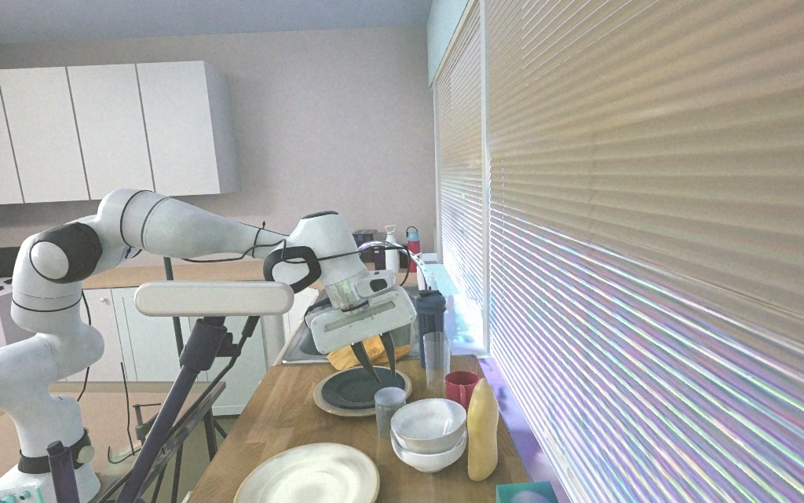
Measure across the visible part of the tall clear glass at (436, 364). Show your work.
Real span ≈ 15.8 cm
Edges: (436, 331), (436, 392)
Span in pixels = 392 - 331 = 61 px
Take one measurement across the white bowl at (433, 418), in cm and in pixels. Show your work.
Real span ≈ 14.4 cm
Edges: (391, 426), (464, 426)
Span in pixels = 464 - 391 = 73 px
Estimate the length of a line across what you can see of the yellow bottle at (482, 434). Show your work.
Real span ≈ 19.2 cm
Edges: (482, 378), (482, 480)
Span in pixels = 480 - 378 = 102 px
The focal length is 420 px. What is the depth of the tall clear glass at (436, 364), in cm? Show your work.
Distance = focal length × real span / span in pixels = 420 × 15.8 / 61 = 108.8 cm
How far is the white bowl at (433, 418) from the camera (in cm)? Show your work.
Distance = focal length × real span / span in pixels = 420 × 14.4 / 73 = 82.8 cm
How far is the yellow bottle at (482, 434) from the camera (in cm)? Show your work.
Distance = focal length × real span / span in pixels = 420 × 19.2 / 102 = 79.1 cm
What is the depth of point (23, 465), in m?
0.903
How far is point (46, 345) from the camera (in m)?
0.899
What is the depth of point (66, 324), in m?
0.875
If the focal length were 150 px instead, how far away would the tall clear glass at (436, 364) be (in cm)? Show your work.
Distance = focal length × real span / span in pixels = 150 × 15.8 / 61 = 38.9 cm
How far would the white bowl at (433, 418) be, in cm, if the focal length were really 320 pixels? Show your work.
Distance = focal length × real span / span in pixels = 320 × 14.4 / 73 = 63.1 cm
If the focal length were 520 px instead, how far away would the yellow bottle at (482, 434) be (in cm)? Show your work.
Distance = focal length × real span / span in pixels = 520 × 19.2 / 102 = 97.9 cm
